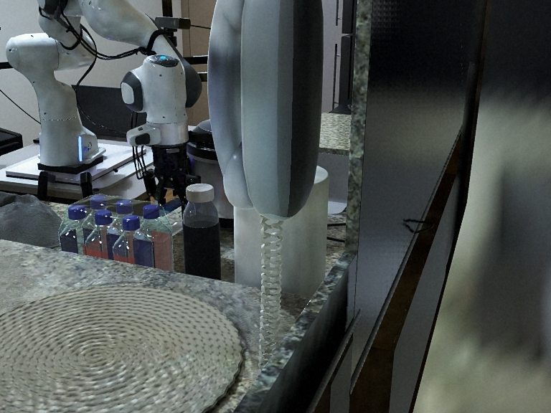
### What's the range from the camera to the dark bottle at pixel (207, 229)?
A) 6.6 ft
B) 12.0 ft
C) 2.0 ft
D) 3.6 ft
D)

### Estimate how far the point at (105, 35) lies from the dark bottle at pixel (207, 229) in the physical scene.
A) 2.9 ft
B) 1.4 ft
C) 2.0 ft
C)

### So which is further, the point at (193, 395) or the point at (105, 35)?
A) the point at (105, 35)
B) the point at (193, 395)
A)

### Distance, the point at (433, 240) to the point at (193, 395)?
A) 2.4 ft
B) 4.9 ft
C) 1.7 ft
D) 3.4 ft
B)

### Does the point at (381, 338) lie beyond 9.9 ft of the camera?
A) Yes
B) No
B)

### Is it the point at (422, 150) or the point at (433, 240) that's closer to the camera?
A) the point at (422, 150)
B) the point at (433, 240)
A)

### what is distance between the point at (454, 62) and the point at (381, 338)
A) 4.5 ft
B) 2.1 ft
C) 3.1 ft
C)

